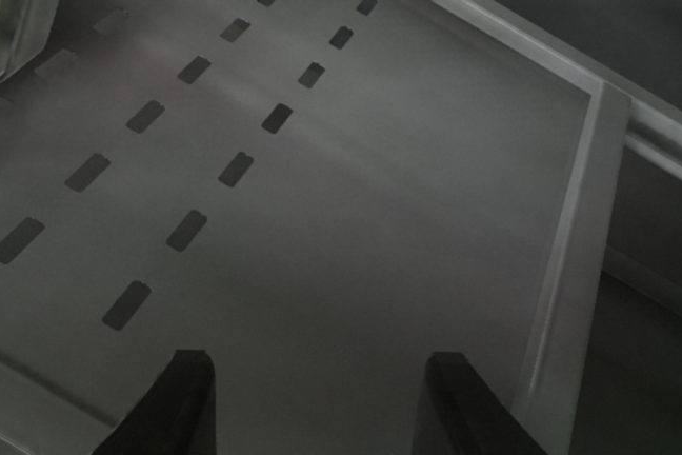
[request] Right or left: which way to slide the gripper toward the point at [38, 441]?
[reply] Left, no doubt.
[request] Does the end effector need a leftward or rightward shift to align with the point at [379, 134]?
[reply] Right, as far as I can tell.
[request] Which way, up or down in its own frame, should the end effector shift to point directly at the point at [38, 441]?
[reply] For pointing at the point at [38, 441], the required vertical shift in the gripper's own frame is down.
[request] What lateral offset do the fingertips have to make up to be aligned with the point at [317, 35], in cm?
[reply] 0.1 centimetres right, more or less.
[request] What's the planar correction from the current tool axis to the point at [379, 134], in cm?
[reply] The gripper should go 2.8 centimetres right and 4.8 centimetres down.
